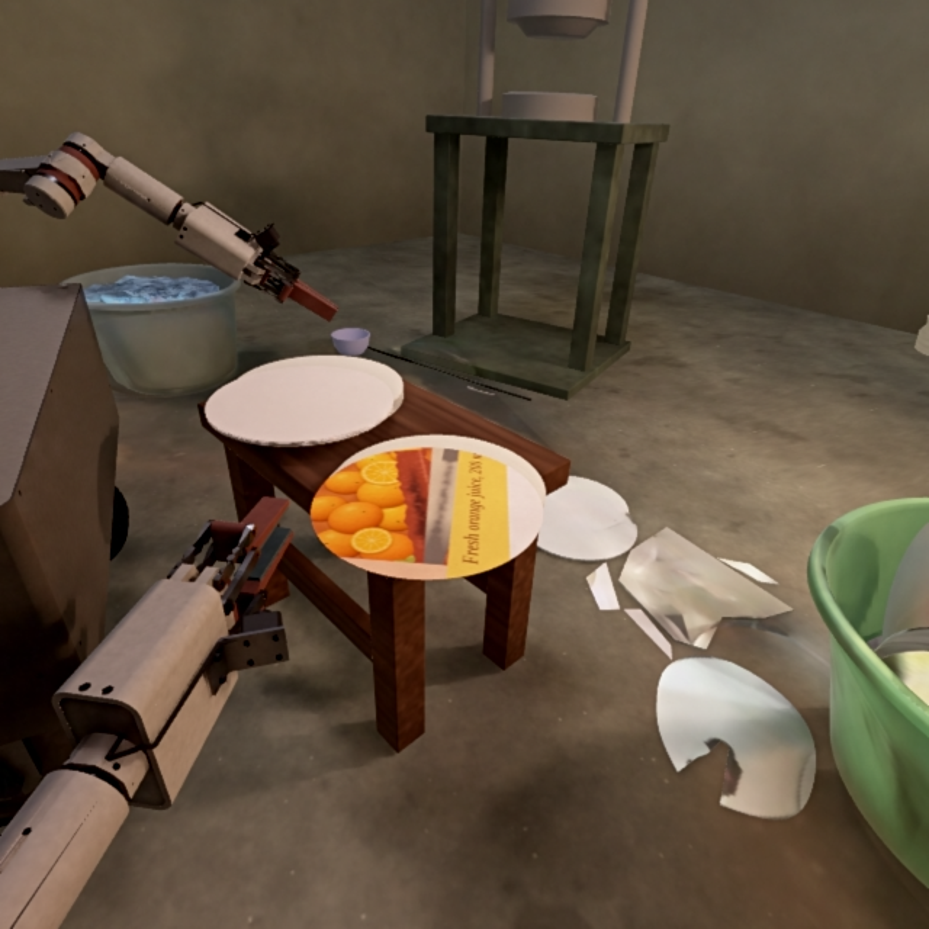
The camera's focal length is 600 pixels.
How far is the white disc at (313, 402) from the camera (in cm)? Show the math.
Physical size ≈ 20.2 cm
Edge pixels: (206, 412), (393, 395)
Size in the image = sqrt((393 - 206)^2 + (412 - 395)^2) = 188 px
Distance from the camera = focal length * physical size / size in the image = 600 * 20.2 / 188 = 64.5 cm
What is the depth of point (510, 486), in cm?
56.7
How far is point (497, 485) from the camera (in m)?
0.568
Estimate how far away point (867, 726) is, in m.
0.523
